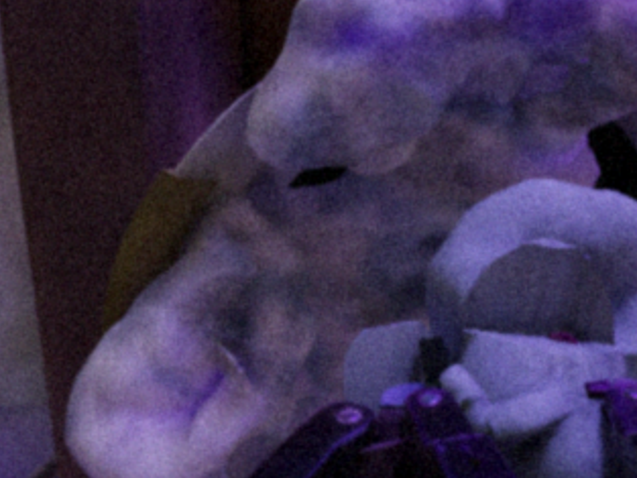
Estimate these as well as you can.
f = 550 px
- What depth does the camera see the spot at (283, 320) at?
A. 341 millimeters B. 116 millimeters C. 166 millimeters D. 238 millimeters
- A
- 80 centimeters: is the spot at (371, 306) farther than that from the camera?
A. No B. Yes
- A
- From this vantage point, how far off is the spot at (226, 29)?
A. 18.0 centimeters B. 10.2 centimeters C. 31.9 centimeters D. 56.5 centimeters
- D
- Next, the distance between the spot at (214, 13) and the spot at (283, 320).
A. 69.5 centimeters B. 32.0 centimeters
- B
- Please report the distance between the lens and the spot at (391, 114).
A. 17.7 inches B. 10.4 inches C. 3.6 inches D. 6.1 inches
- B
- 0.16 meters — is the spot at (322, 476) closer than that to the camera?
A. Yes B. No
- A
